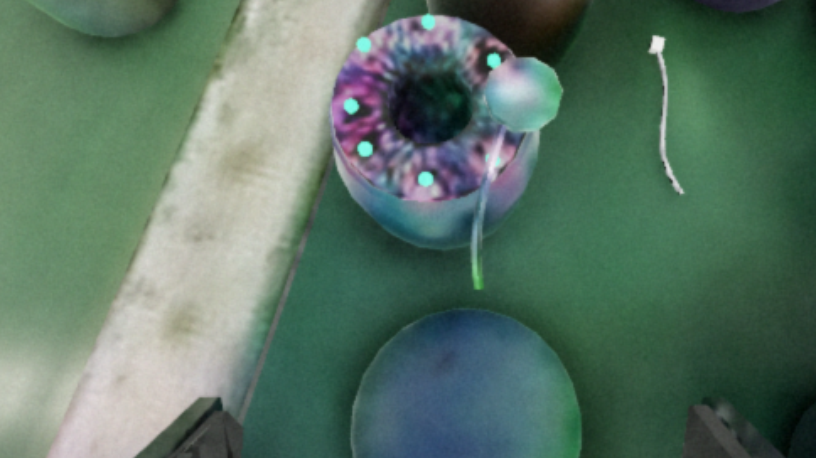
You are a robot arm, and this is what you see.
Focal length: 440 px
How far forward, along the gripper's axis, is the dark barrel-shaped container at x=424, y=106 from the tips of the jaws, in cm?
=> 3.9 centimeters
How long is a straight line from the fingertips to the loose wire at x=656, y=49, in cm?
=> 13.4 centimeters
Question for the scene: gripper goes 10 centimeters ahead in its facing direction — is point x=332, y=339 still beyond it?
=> no
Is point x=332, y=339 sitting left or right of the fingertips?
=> left
